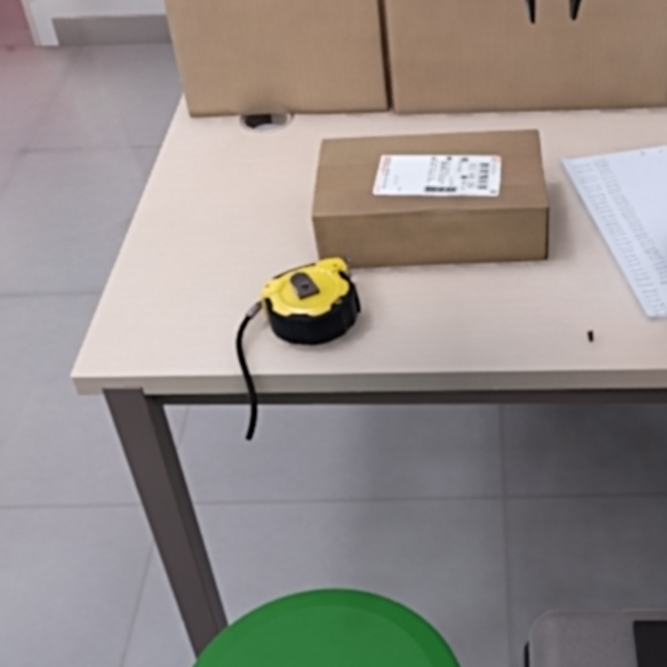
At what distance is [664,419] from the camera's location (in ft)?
6.281

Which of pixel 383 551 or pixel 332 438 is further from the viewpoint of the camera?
pixel 332 438

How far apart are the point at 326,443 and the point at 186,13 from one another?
88.8 centimetres

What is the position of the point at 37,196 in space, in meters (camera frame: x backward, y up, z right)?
(-2.705, 0.330, -0.710)

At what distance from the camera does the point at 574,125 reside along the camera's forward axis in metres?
1.313

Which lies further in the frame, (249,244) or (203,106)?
(203,106)

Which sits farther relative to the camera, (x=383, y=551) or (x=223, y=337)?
(x=383, y=551)

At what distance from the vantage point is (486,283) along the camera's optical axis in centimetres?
109.6

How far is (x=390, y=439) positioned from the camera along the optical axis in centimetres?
195.7

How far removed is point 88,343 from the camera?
3.577 feet

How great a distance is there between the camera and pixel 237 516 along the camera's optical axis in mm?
1863

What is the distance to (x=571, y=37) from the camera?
1.280 meters

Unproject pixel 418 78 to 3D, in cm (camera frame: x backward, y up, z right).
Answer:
(-133.5, 31.5, 10.7)

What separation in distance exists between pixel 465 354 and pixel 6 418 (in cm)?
133.5

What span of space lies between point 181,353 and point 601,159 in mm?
545

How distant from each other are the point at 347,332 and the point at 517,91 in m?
0.457

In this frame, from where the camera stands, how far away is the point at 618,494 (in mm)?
1796
